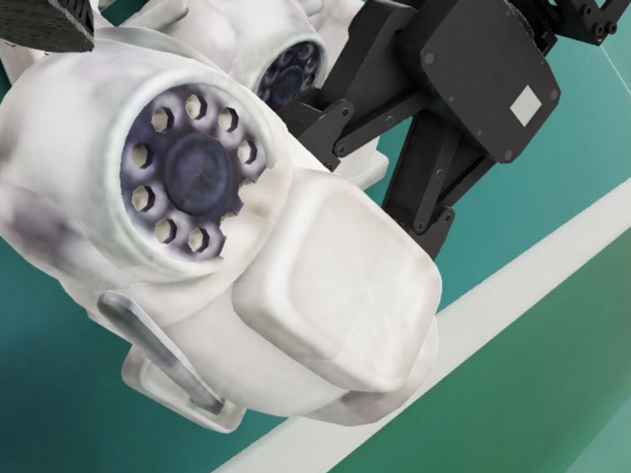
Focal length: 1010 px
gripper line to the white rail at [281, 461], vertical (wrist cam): Down: 10 cm
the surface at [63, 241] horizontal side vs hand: Left
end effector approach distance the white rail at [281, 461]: 39 cm
